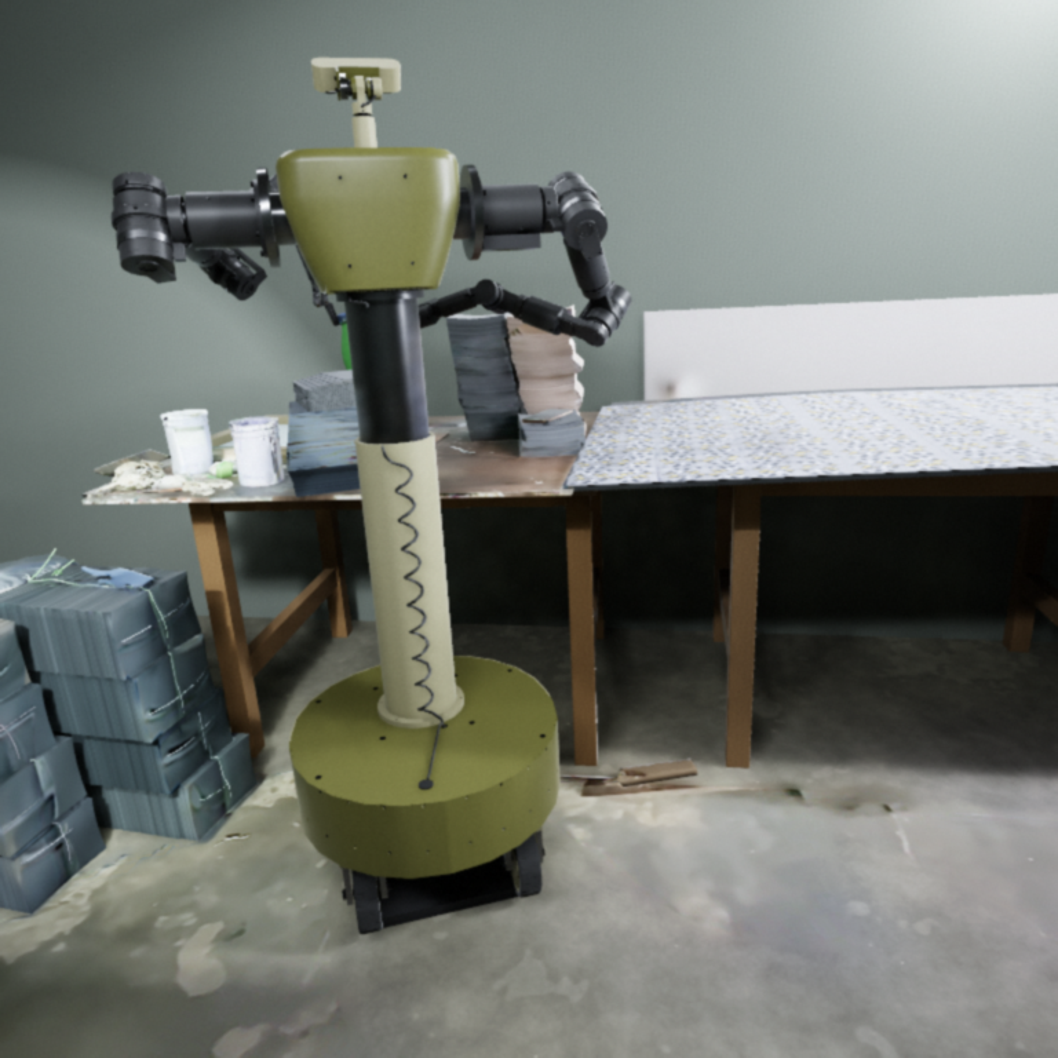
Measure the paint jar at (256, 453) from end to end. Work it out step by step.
Real size ≈ 17.5 cm
Edges: (253, 417), (259, 486)
Size in pixels = sqrt((259 - 253)^2 + (486 - 417)^2) = 69 px
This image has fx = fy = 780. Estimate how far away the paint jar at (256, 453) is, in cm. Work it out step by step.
Distance from the camera = focal length * real size / size in pixels = 780 * 17.5 / 69 = 197.8 cm
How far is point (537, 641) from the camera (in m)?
2.818
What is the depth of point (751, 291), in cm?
245.8
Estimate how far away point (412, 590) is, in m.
1.568
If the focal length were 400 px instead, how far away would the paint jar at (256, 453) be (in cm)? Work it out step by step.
Distance from the camera = focal length * real size / size in pixels = 400 * 17.5 / 69 = 101.4 cm
